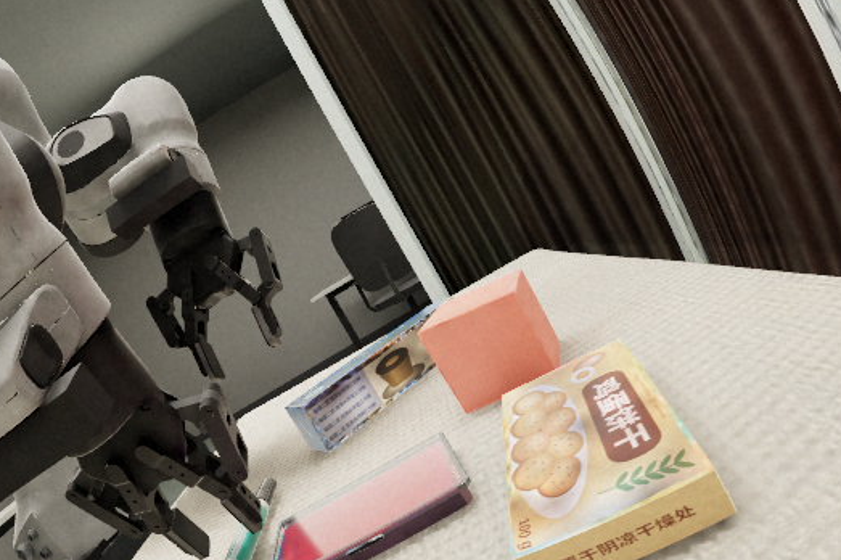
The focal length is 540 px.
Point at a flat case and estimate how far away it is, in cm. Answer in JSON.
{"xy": [375, 523], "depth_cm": 26.1}
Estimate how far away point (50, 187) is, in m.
0.286
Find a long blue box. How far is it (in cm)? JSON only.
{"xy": [327, 422], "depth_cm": 46.1}
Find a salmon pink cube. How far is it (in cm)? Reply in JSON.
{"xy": [486, 366], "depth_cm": 36.9}
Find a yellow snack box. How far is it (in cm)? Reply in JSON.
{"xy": [562, 428], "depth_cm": 24.1}
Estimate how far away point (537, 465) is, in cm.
22.2
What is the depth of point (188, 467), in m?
0.283
